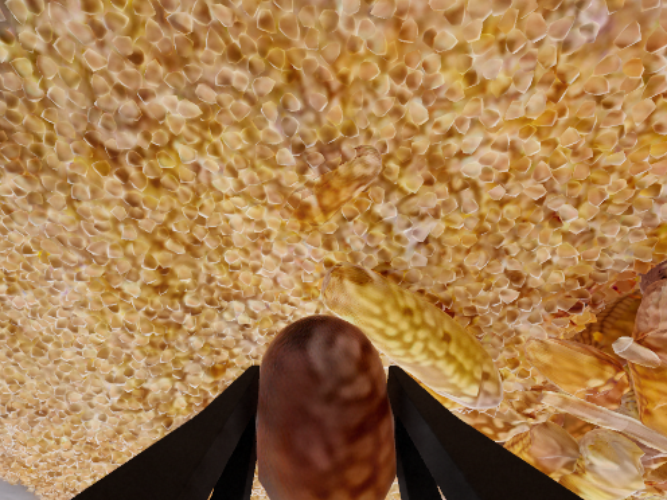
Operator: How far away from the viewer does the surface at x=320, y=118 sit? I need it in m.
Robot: 0.146
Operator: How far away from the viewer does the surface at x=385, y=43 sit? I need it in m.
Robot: 0.142
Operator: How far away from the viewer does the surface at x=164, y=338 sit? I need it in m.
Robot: 0.187
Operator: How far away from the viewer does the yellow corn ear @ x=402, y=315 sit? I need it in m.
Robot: 0.160
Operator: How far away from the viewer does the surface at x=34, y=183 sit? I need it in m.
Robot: 0.150
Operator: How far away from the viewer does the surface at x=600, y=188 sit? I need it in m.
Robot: 0.171
